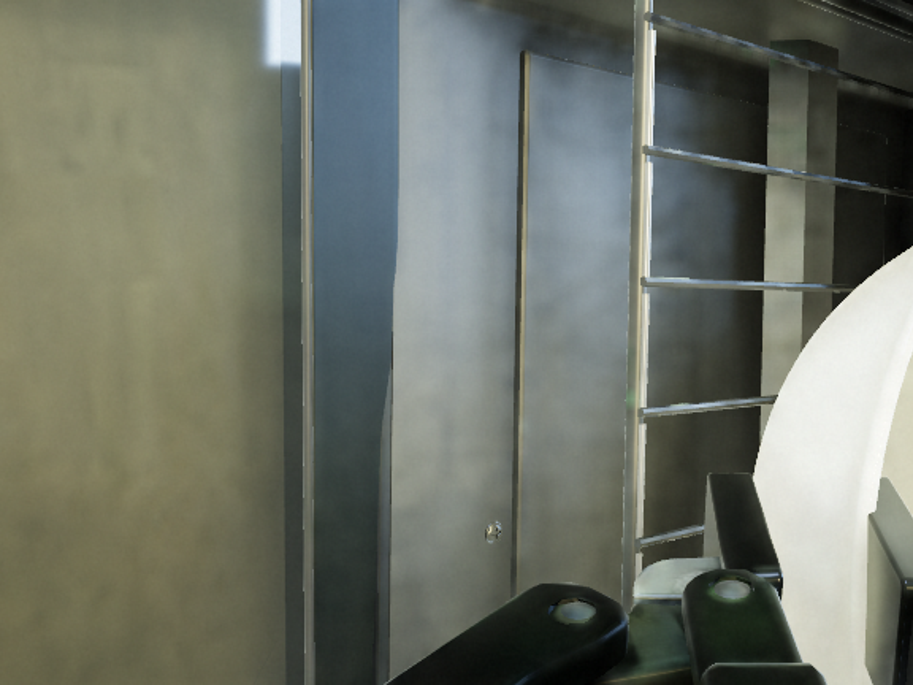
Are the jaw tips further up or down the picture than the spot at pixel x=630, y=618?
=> Up.
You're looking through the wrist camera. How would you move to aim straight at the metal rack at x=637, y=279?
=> Left by 2.5cm and up by 3.6cm.
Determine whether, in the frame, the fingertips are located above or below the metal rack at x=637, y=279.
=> Below.
